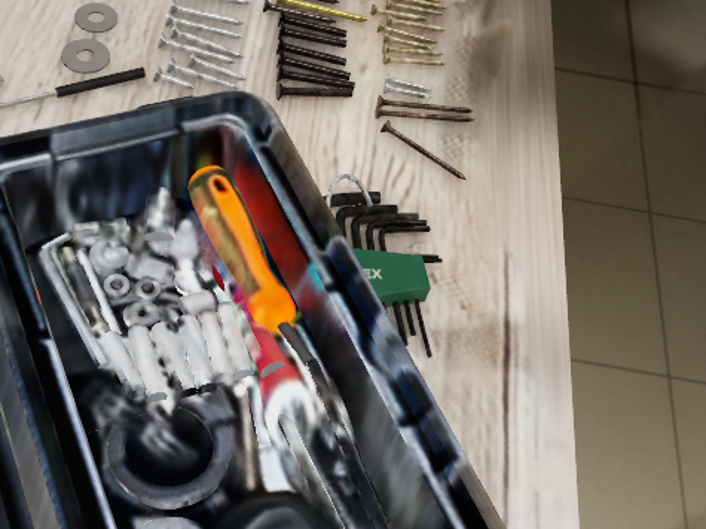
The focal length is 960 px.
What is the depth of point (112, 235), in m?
0.371
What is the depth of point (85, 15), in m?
0.488
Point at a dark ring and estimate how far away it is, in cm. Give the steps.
Location: (156, 477)
Endpoints: (175, 405), (208, 503)
Apparent size = √((208 − 175)² + (503 − 405)²) = 103 px
Actual size ≈ 3.6 cm
Distance from the camera = focal length × actual size ÷ apparent size = 960 × 3.6 ÷ 103 = 33.6 cm
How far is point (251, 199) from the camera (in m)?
0.367
